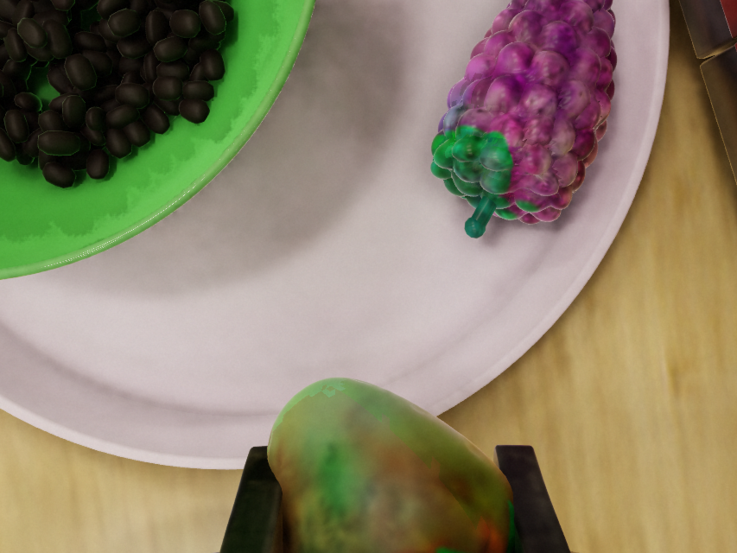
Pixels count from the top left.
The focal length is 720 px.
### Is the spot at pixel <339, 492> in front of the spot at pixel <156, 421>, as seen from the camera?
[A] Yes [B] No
A

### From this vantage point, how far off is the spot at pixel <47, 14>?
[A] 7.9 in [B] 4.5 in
A

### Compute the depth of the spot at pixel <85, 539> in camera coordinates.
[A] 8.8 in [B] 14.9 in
A

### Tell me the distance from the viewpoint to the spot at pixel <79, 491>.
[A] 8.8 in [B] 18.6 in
A

